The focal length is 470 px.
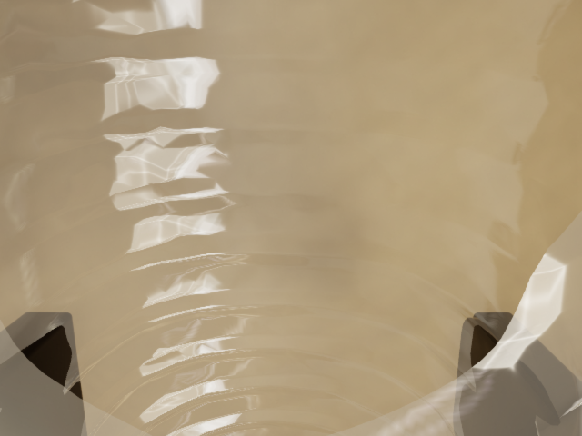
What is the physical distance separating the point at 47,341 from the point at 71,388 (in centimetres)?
1.0

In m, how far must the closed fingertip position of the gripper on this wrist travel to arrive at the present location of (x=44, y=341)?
0.033

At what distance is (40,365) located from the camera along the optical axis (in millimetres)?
59

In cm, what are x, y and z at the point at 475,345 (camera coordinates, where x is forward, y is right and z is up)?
(6.5, 2.5, -1.8)

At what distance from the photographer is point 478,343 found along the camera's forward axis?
0.064m

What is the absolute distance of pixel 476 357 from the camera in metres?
0.064

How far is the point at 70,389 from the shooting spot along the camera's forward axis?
66 mm

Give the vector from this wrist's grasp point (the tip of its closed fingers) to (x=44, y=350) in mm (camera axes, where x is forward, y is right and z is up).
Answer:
(-16, -28, 5)

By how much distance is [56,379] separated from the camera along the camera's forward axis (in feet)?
0.205

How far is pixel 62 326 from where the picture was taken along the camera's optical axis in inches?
2.52

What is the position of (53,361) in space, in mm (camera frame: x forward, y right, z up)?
(62, -31, -19)

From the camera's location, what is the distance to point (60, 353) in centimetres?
6.4

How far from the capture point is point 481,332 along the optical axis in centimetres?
6.3

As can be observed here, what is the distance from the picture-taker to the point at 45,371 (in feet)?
0.196

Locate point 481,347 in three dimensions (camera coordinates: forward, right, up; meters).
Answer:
(0.063, 0.025, -0.017)

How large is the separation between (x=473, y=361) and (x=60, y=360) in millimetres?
56

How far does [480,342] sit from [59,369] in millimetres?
56
